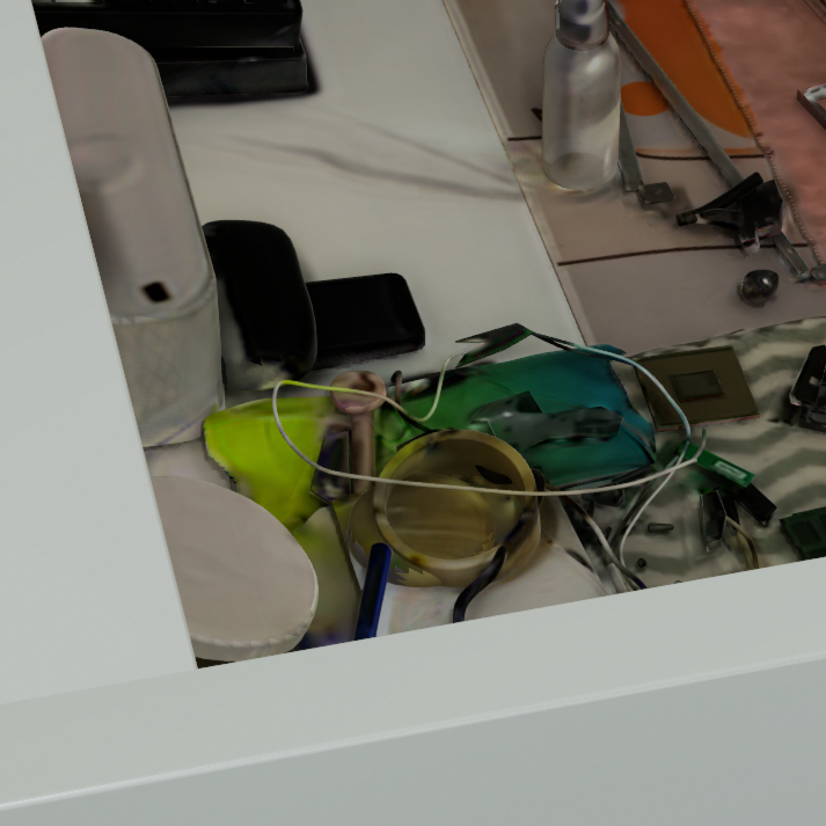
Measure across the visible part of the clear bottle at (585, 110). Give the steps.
Physical span ≈ 3.1 cm
Edge pixels: (542, 109), (619, 111)
Apparent span = √((619 - 542)² + (111 - 109)²) = 77 px
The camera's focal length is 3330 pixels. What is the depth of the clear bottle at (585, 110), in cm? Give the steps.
Distance from the camera = focal length · physical span / apparent span = 3330 · 3.1 / 77 = 134.1 cm
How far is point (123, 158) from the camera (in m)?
1.248
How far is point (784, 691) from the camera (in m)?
0.445
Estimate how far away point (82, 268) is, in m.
0.497
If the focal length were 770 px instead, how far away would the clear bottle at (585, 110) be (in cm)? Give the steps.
Distance from the camera = focal length · physical span / apparent span = 770 · 3.1 / 77 = 31.0 cm
